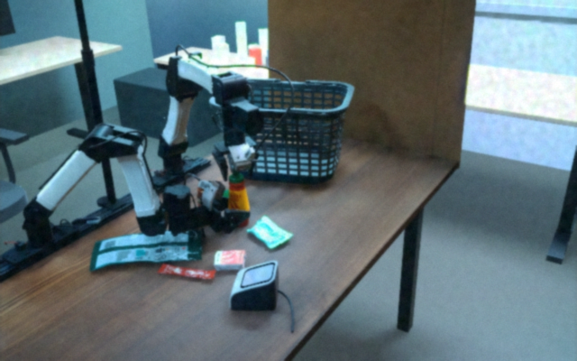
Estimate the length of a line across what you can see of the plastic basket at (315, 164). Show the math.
Physical size ≈ 37.3 cm
Edge pixels: (285, 183), (307, 80)
Size in the image = √((307 - 285)² + (183 - 80)²) = 105 px
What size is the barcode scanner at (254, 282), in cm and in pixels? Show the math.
Physical size ≈ 10.6 cm
Edge pixels: (254, 265), (254, 311)
Size in the image = 311 - 265 = 46 px
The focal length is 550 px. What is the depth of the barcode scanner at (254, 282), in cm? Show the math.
Depth = focal length × physical size / size in the image = 550 × 10.6 / 46 = 126.7 cm
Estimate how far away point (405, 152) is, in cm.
200.3
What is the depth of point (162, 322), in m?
1.224
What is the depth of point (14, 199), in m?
2.322
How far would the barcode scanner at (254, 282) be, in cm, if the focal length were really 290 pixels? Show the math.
Depth = focal length × physical size / size in the image = 290 × 10.6 / 46 = 66.8 cm
